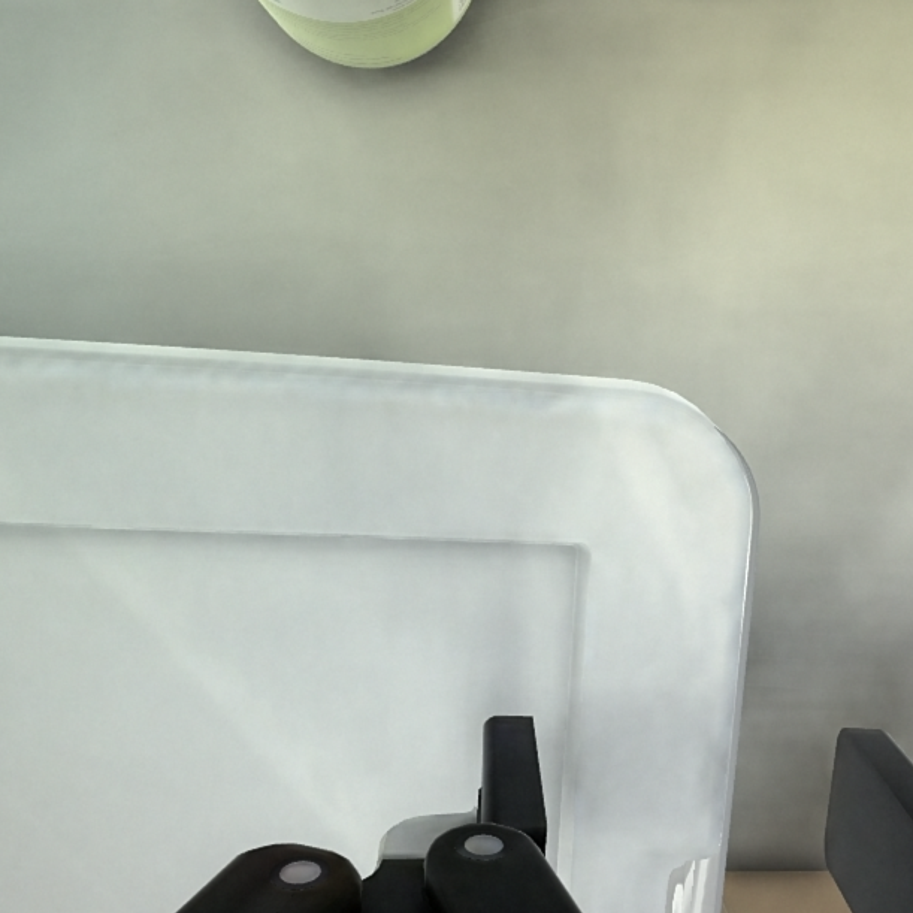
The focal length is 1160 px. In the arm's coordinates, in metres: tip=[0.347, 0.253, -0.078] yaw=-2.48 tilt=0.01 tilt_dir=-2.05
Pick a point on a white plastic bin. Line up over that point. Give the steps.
White plastic bin: at (701, 909)
Spot straight below the gripper: (667, 756)
Gap right in the image ≈ 0.008 m
Gap up in the image ≈ -0.027 m
Image right, in the arm's axes = (cos(yaw), sin(yaw)) = (cos(-2.48), sin(-2.48)) = (-0.789, -0.614)
Image up, in the arm's axes = (-sin(yaw), cos(yaw)) = (0.614, -0.789)
Move = gap right * image right + gap up * image up = 0.008 * (-0.789, -0.614) + (-0.027) * (0.614, -0.789) = (-0.023, 0.016) m
Target = tip + move = (0.347, 0.253) + (-0.023, 0.016) = (0.324, 0.269) m
Length of the move = sqrt((-0.023)^2 + 0.016^2) = 0.028 m
Lined up already (within 0.02 m)? 0.028 >= 0.02, so no
